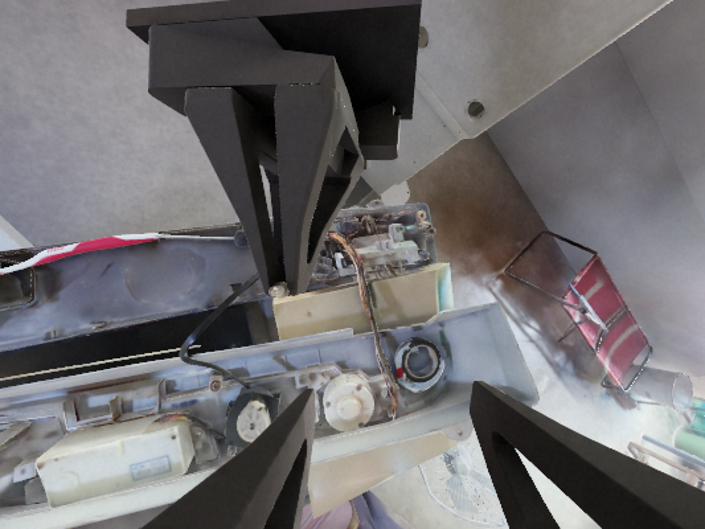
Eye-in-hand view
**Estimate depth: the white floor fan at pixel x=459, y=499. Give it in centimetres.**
85.6 cm

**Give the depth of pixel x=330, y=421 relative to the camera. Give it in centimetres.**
27.8 cm

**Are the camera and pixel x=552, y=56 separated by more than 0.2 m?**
yes

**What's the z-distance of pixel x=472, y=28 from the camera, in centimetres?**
28.8 cm

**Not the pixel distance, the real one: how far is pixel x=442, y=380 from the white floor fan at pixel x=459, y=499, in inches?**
34.1 in

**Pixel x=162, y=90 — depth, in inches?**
3.7 in

